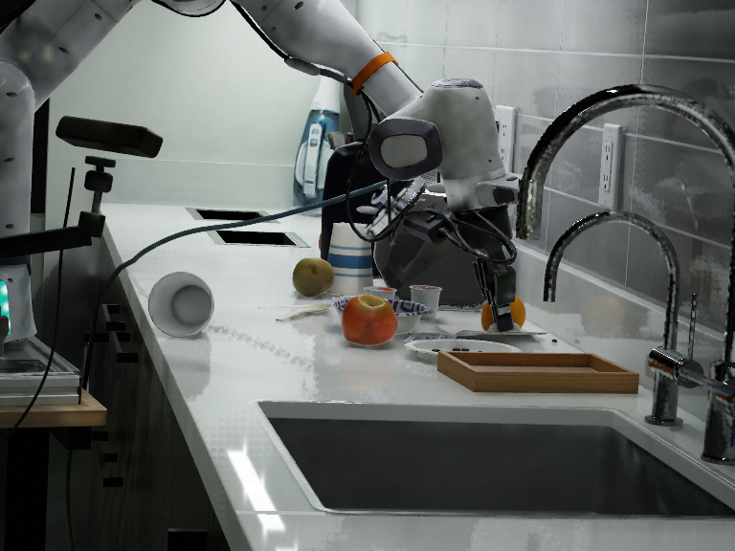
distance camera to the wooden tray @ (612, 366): 8.0 feet.
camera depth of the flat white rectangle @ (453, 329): 9.2 feet.
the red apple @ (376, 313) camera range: 8.6 feet.
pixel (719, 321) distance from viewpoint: 7.3 feet.
